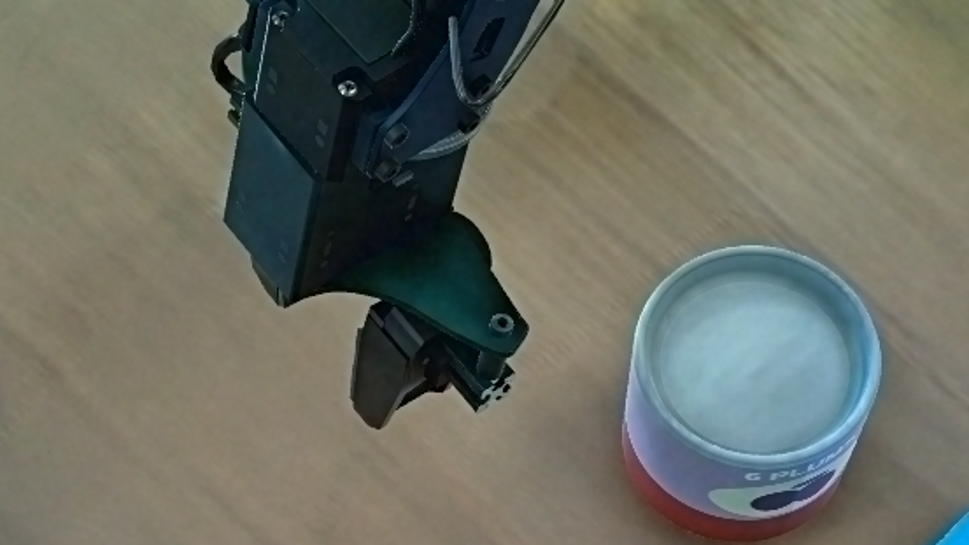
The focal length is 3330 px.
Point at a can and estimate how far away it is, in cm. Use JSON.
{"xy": [747, 377], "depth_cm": 89.6}
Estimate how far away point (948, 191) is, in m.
0.974
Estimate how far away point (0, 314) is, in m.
0.959
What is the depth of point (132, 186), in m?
0.975
